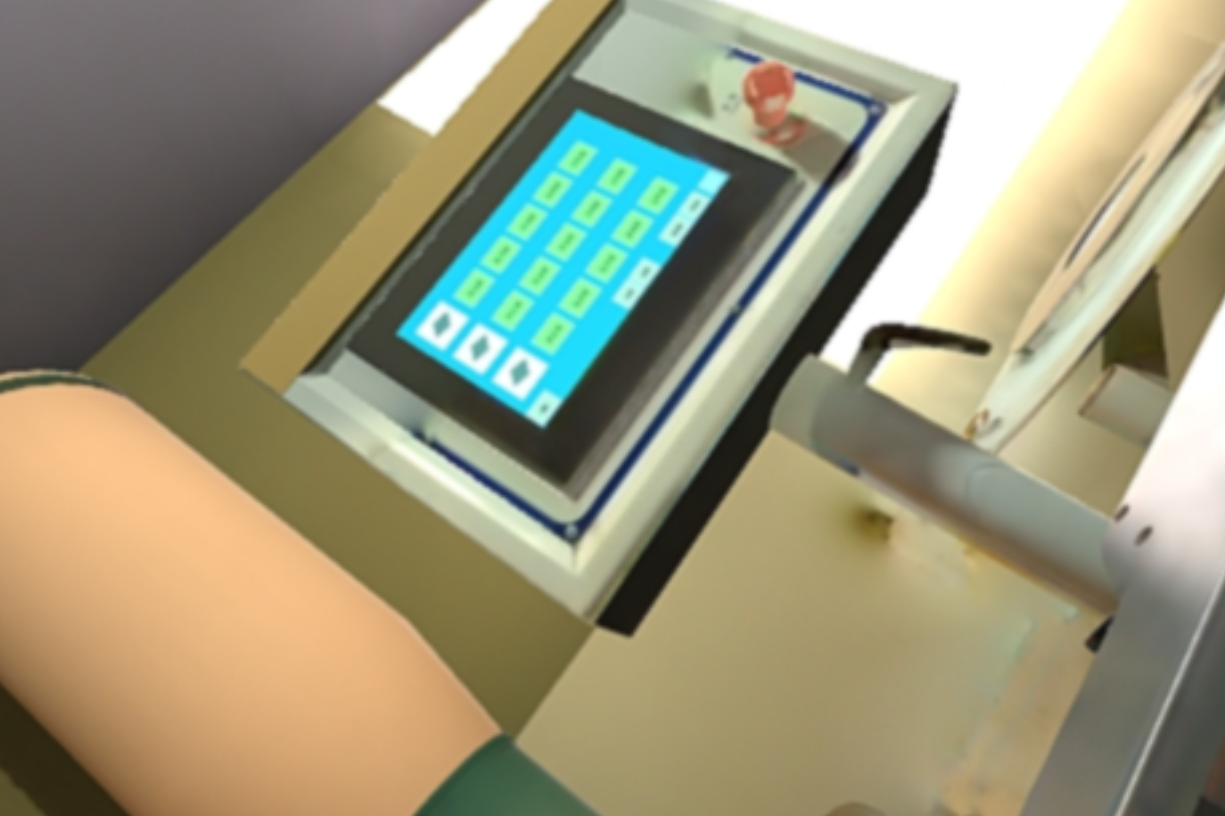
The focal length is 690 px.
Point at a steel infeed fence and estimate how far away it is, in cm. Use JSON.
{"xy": [1212, 464], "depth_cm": 28.5}
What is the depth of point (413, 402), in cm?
47.5
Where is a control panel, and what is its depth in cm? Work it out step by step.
Location: (688, 62)
Endpoints: (419, 500), (743, 10)
Span in the image = √((743 − 419)² + (500 − 10)²) = 587 px
Actual span ≈ 43.6 cm
Distance from the camera = focal length × actual span ÷ span in the image = 690 × 43.6 ÷ 587 = 51.3 cm
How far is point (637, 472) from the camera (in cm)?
43.2
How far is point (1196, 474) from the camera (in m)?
0.292
